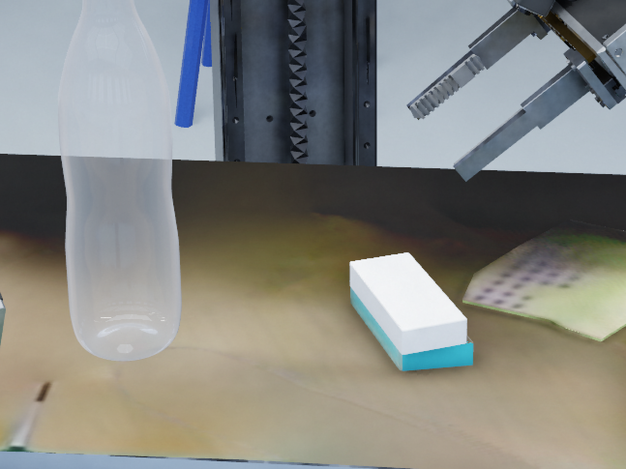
Measure the clear bottle @ [140, 269] to the white block @ [441, 323], straight line. -> 0.20 m
Where along the depth axis is pixel [107, 360], counting from the camera? -> 1.41 m
Tell me the distance from the viewpoint to the clear bottle @ [140, 269]. -> 1.37 m
Is pixel [243, 60] at a shallower depth than pixel [574, 373]? -> no
Depth of pixel [621, 403] from the viewer? -> 1.35 m
Assess if pixel [235, 33] is at a larger distance from the camera than pixel [44, 284]. -> yes
Report the depth value at the white block @ [441, 323]. -> 1.38 m
In the actual world, pixel [235, 33] is how far from pixel [44, 284]? -> 0.39 m
